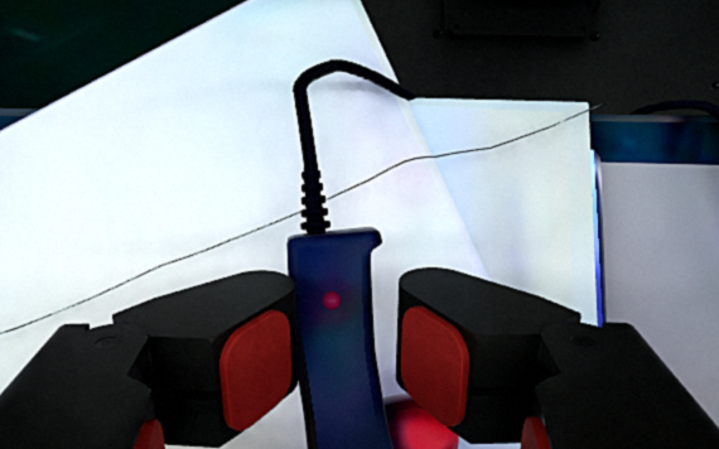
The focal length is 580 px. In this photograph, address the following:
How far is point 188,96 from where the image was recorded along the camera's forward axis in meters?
0.293

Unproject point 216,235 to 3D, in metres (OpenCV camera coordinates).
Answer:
(-0.071, 0.005, 0.284)

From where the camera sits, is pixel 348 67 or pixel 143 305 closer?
pixel 143 305

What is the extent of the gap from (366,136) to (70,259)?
15.8 centimetres

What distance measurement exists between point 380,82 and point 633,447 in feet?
0.678

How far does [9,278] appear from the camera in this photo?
27.2 centimetres

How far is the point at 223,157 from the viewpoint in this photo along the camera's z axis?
0.290m

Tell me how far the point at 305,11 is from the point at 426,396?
0.211 metres

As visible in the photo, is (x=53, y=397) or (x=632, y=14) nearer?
(x=53, y=397)

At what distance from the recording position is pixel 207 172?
28.8 centimetres

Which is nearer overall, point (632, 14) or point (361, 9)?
point (361, 9)

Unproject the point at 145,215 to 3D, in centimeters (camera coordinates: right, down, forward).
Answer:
(-10.5, -0.5, 28.2)

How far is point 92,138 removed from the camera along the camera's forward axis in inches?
11.25

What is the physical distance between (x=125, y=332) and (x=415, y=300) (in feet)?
0.286

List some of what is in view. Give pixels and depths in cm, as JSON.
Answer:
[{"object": "flat rectangular panel", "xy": [598, 183], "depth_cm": 31.3}]

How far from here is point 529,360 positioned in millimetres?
166

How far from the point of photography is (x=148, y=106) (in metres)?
0.290

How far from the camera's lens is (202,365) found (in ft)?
0.529
